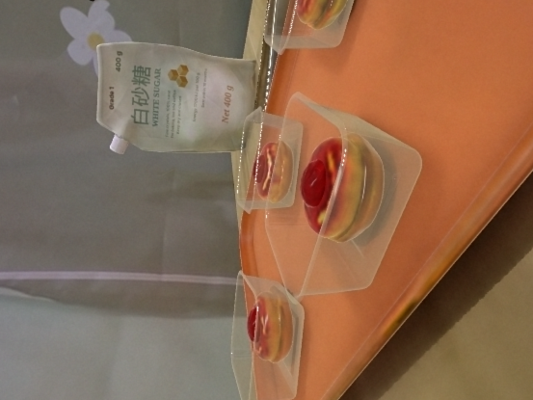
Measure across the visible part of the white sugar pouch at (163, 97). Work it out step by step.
Actual size ≈ 19.5 cm
Endpoints: (97, 93), (254, 104)
Size in the image = √((254 − 97)² + (104 − 93)²) = 157 px
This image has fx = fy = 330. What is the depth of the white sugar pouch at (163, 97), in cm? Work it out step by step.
Distance = focal length × actual size ÷ size in the image = 330 × 19.5 ÷ 157 = 41.0 cm
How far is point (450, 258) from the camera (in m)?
0.077
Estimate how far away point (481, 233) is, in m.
0.084
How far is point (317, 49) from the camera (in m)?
0.199
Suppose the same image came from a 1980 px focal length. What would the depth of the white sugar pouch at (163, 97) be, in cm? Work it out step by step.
Distance = focal length × actual size ÷ size in the image = 1980 × 19.5 ÷ 157 = 245.9 cm
